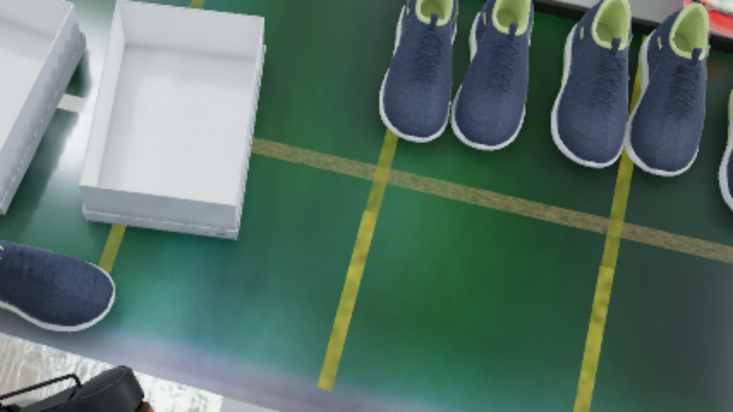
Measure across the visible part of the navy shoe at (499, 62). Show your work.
Real span ≈ 8.8 cm
Opposite edges: (470, 55), (528, 69)
Span in pixels = √((528 − 470)² + (69 − 55)²) = 60 px
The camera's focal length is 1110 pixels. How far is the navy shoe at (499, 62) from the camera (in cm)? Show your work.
Depth = focal length × real span ÷ span in pixels = 1110 × 8.8 ÷ 60 = 162.8 cm
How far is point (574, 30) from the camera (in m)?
1.726
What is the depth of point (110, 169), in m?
1.685
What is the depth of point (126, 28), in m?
1.721
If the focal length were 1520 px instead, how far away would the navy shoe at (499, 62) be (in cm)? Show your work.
Depth = focal length × real span ÷ span in pixels = 1520 × 8.8 ÷ 60 = 222.9 cm
